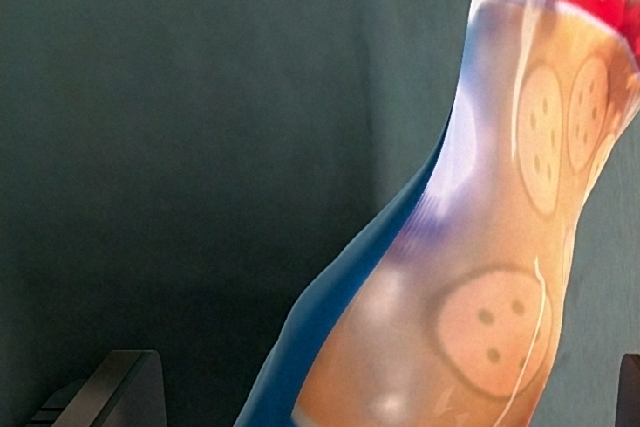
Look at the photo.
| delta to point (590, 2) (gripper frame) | right by 3.2 centimetres, up by 6.4 centimetres and forward by 0.9 centimetres |
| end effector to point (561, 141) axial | 0.8 centimetres |
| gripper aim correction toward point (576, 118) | right by 3.2 centimetres and up by 4.5 centimetres |
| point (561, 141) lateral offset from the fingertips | right by 2.8 centimetres |
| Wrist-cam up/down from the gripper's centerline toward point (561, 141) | up |
